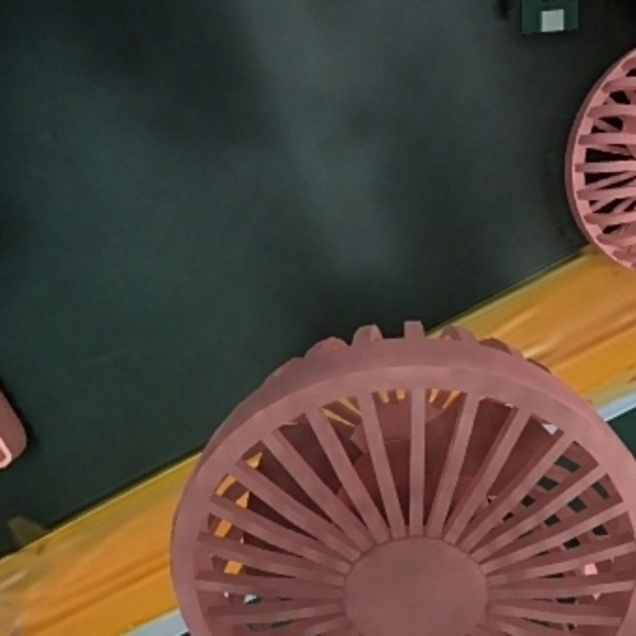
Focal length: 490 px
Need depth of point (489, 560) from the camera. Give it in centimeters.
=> About 8.5 cm from the camera.
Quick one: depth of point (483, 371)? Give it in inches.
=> 3.0 in from the camera.
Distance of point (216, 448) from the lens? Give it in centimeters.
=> It's about 8.7 cm away.
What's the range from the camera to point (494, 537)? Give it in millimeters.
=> Approximately 83 mm.
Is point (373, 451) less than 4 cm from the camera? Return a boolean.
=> False
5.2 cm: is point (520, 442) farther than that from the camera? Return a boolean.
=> True
